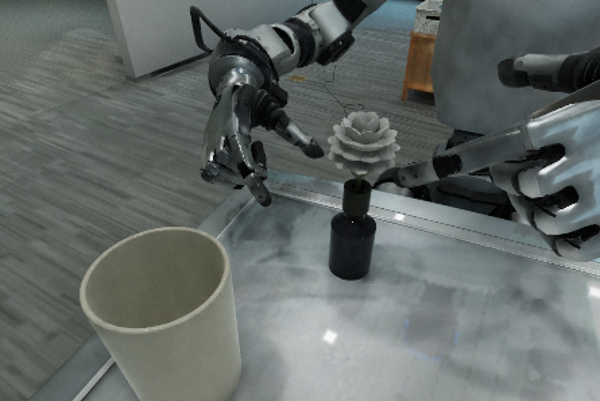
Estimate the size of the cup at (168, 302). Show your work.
Real size ≈ 13.1 cm
Edges: (126, 237), (229, 397)
Size in pixels = √((229 - 126)² + (397 - 237)²) = 190 px
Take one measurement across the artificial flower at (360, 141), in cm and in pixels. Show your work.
Real size ≈ 4.9 cm
Edges: (343, 118), (382, 171)
Size in pixels = √((382 - 343)² + (171 - 118)²) = 66 px
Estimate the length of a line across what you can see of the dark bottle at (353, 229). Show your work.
Real size ≈ 4.1 cm
Edges: (330, 228), (375, 231)
Size in pixels = √((375 - 330)² + (231 - 228)²) = 45 px
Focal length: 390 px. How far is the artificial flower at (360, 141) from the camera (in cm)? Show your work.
Depth = focal length · real size / size in pixels = 390 · 4.9 / 66 = 29.0 cm
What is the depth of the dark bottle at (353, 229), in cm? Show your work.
Depth = focal length · real size / size in pixels = 390 · 4.1 / 45 = 35.5 cm
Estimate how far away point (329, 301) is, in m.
0.357
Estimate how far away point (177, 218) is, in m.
1.770
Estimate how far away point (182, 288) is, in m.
0.294
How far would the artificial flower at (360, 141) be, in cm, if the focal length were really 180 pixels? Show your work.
Depth = focal length · real size / size in pixels = 180 · 4.9 / 66 = 13.4 cm
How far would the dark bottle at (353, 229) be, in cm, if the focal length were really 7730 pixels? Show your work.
Depth = focal length · real size / size in pixels = 7730 · 4.1 / 45 = 704.3 cm
